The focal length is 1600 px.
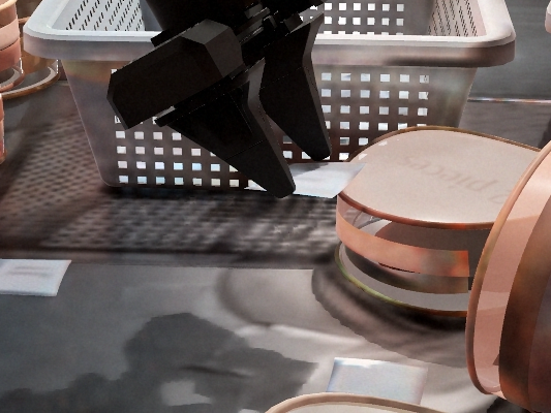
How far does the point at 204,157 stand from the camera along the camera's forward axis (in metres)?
1.060

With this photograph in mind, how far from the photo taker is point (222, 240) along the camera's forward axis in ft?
3.298

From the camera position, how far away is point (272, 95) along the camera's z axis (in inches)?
34.71

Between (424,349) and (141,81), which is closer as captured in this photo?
(141,81)

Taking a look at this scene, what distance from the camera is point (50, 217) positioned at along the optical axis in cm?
103.8

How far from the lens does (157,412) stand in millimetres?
798

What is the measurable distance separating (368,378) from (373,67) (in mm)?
259

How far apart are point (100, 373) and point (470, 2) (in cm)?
43.3

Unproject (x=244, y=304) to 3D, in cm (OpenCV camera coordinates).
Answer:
(-1.8, 5.6, 91.7)

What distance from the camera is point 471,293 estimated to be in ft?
2.410

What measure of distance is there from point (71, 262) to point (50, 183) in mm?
139

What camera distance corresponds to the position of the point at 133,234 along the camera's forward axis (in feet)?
3.319

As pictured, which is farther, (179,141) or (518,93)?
(518,93)

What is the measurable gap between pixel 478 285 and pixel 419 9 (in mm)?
655

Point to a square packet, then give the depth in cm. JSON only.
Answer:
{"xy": [42, 284], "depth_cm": 93.4}

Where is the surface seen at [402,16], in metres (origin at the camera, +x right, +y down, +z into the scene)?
(0.108, -0.162, 1.356)

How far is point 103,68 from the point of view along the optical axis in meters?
1.024

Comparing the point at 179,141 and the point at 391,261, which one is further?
the point at 179,141
